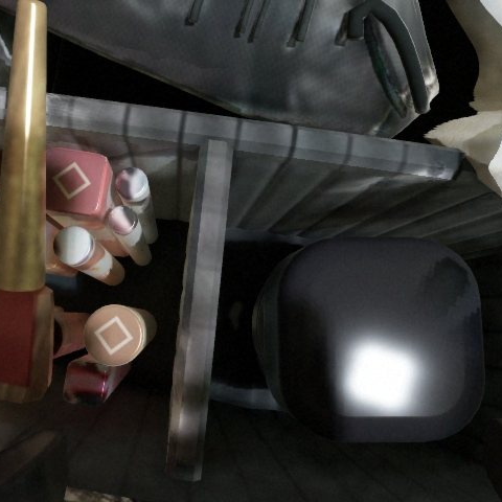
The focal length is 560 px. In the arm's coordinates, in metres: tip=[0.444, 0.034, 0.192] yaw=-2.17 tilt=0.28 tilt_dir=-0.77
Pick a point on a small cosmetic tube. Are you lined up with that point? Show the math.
Small cosmetic tube: at (68, 240)
Going straight down, the gripper lands at: (212, 367)
Error right in the picture: about -0.049 m
Error up in the picture: about 0.049 m
Picture right, in the arm's axes = (cos(yaw), sin(yaw)) = (cos(-2.17), sin(-2.17)) = (-0.564, -0.826)
Picture up, in the arm's axes = (-sin(yaw), cos(yaw)) = (0.826, -0.564)
Move = error right * picture right + error up * picture up = -0.049 * (-0.564, -0.826) + 0.049 * (0.826, -0.564) = (0.068, 0.013) m
Goal = tip + move = (0.444, 0.034) + (0.068, 0.013) = (0.512, 0.047) m
Distance to move = sqrt(0.068^2 + 0.013^2) = 0.069 m
Lined up (within 0.02 m)? 0.069 >= 0.02, so no
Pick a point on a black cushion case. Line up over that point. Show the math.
Black cushion case: at (359, 370)
Going straight down, the gripper lands at: (212, 367)
Error right in the picture: about 0.042 m
Error up in the picture: about 0.007 m
Picture right, in the arm's axes = (cos(yaw), sin(yaw)) = (cos(-2.17), sin(-2.17)) = (-0.564, -0.826)
Picture up, in the arm's axes = (-sin(yaw), cos(yaw)) = (0.826, -0.564)
Move = error right * picture right + error up * picture up = 0.042 * (-0.564, -0.826) + 0.007 * (0.826, -0.564) = (-0.018, -0.039) m
Goal = tip + move = (0.444, 0.034) + (-0.018, -0.039) = (0.426, -0.005) m
Distance to move = sqrt((-0.018)^2 + (-0.039)^2) = 0.043 m
Lined up before moving (within 0.02 m)? 0.043 >= 0.02, so no
